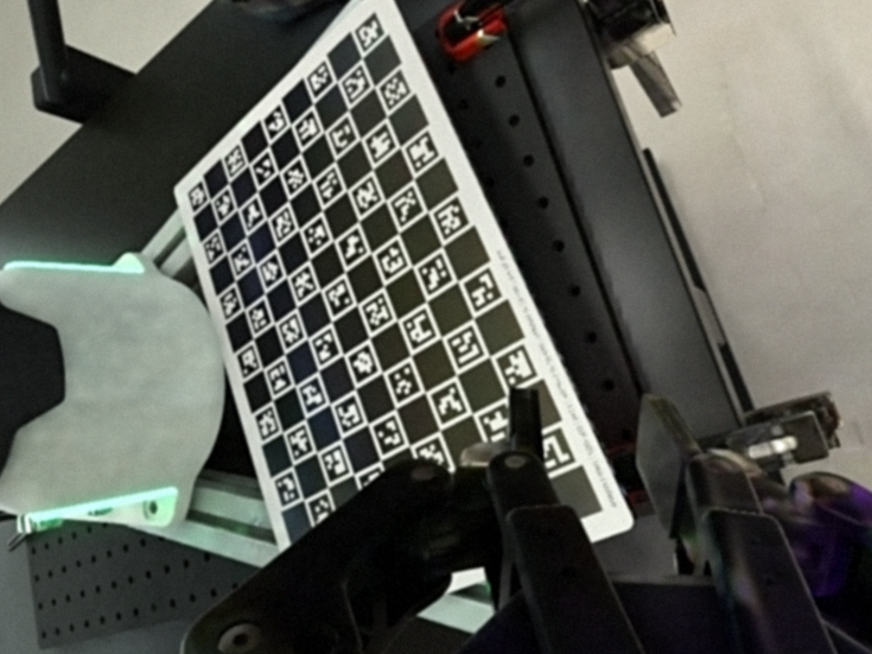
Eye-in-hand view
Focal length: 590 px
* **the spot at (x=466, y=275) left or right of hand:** Left.
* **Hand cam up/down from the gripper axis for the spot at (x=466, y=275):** Up.
